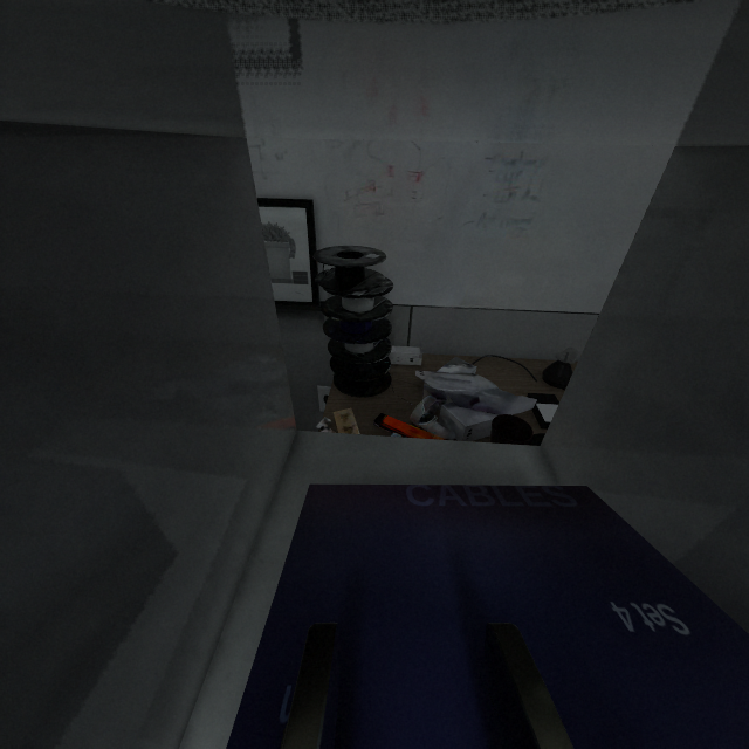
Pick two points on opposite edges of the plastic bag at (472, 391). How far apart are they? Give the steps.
True size ~ 31.0 cm
Endpoints: (422, 381), (534, 404)
Size in pixels = sqrt((534 - 422)**2 + (404 - 381)**2) = 114 px
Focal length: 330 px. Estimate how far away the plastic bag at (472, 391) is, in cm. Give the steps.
Distance from the camera = focal length * true size / size in pixels = 330 * 31.0 / 114 = 89.7 cm
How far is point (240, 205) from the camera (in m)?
0.22
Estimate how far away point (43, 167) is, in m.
0.10
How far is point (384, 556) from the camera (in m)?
0.15
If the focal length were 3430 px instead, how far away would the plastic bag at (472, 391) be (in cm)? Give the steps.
Distance from the camera = focal length * true size / size in pixels = 3430 * 31.0 / 114 = 932.7 cm
